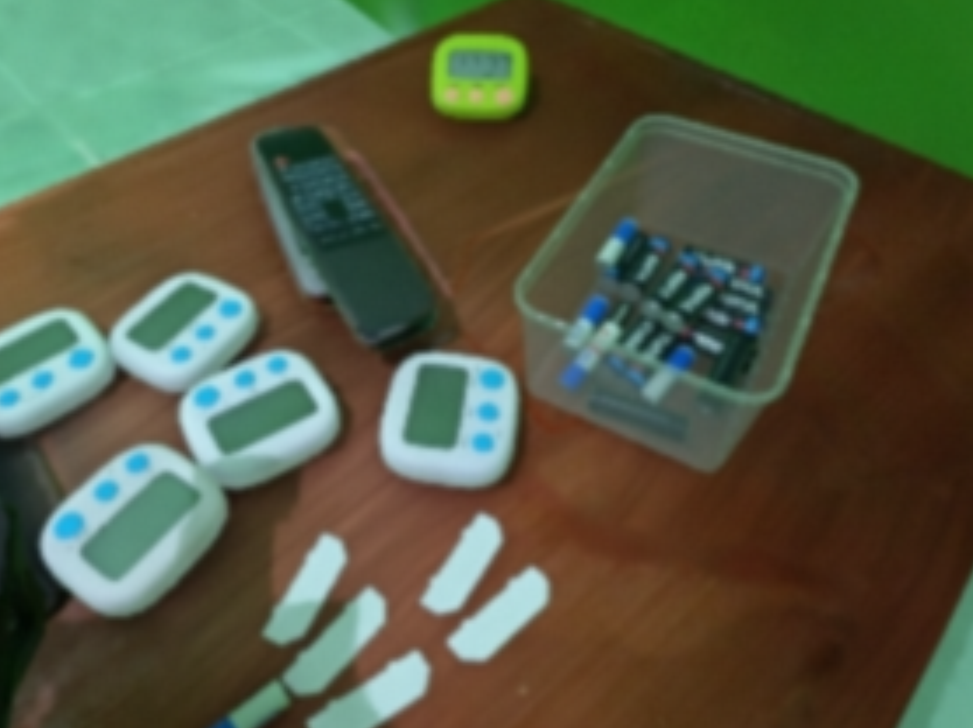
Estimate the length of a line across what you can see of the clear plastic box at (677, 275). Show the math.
Physical size ~ 12.9 cm
Edges: (560, 224), (804, 332)
Size in the image = sqrt((804 - 560)**2 + (332 - 224)**2) = 267 px
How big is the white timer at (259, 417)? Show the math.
Physical size ~ 7.3 cm
Edges: (193, 451), (325, 385)
Size in the image = sqrt((325 - 193)**2 + (451 - 385)**2) = 148 px
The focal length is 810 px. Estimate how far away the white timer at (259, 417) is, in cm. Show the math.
Depth = focal length * physical size / size in the image = 810 * 7.3 / 148 = 40.0 cm
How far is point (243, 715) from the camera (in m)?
0.315
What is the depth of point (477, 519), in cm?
38.3
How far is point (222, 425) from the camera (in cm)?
40.6
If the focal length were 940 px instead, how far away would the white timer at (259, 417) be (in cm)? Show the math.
Depth = focal length * physical size / size in the image = 940 * 7.3 / 148 = 46.4 cm
